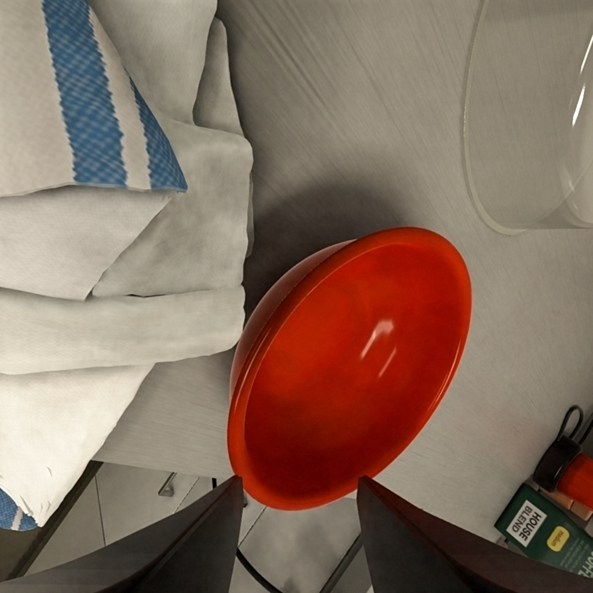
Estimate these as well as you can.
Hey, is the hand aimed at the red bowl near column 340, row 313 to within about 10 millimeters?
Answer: No.
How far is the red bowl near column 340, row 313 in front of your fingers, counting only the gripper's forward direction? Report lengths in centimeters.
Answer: 13.1 centimeters.
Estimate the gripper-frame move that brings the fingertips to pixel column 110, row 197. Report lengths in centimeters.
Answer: Left 4.5 centimeters, up 8.9 centimeters and forward 0.9 centimeters.
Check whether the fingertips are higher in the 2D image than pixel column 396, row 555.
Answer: Yes.
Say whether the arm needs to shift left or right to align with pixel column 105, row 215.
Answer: Left.
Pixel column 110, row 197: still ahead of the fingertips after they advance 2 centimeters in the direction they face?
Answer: No.
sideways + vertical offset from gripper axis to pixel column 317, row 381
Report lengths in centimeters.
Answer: Right 1.4 centimeters and down 5.6 centimeters.
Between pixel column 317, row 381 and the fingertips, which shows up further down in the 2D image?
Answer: The fingertips.
